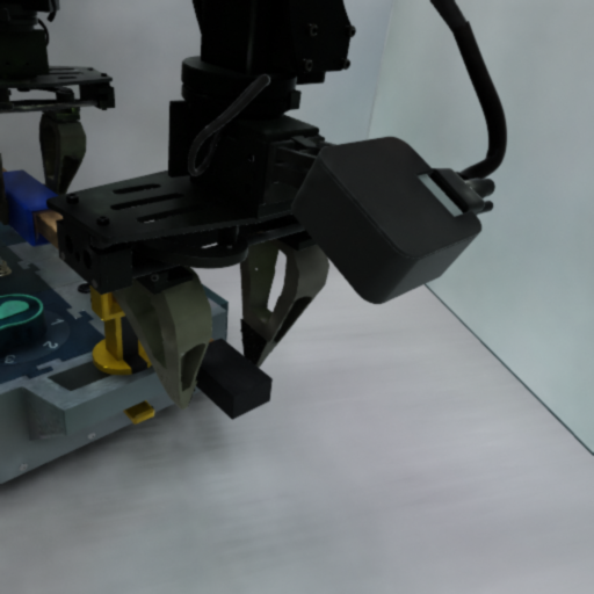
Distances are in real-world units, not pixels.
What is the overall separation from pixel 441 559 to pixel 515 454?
0.466 ft

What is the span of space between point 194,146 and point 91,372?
25.6 cm

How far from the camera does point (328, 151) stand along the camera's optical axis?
18.0cm

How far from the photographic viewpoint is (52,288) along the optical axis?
474 millimetres

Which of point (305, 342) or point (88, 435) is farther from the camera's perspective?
point (305, 342)

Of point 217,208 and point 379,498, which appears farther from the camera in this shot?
point 379,498

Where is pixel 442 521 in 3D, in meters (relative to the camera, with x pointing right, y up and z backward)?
(0.108, -0.167, -0.415)

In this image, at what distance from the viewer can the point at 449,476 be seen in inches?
17.94

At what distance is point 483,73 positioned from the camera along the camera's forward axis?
222 mm

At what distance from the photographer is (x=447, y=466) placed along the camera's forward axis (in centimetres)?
46.4

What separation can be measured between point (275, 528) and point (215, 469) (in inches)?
2.75

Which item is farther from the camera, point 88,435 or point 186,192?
point 88,435

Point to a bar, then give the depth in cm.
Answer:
(241, 384), 28.5 cm

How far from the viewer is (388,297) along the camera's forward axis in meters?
0.18

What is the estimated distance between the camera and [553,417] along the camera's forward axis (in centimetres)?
53.7

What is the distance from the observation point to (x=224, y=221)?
21.5 centimetres

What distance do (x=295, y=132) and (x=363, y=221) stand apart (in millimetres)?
63

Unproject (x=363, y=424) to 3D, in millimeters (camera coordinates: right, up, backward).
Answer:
(60, -114, -499)
